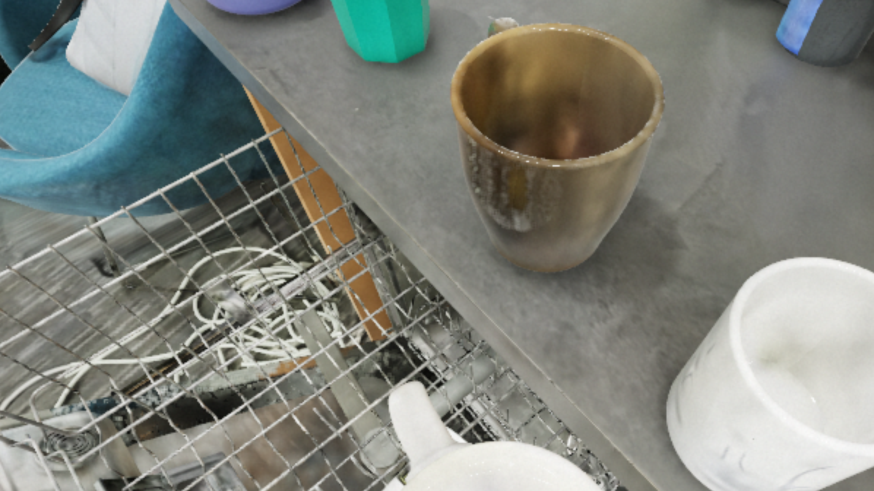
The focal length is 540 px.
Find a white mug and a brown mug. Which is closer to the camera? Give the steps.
White mug: at (833, 401), depth ≈ 26.4 cm
Brown mug: at (535, 127), depth ≈ 32.5 cm
Comparison: 26.4 < 32.5
Closer to the camera: white mug
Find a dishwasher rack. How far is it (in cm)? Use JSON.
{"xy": [380, 444], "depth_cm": 55.2}
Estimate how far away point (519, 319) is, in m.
0.312
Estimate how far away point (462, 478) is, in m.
0.137
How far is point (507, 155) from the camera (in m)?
0.230
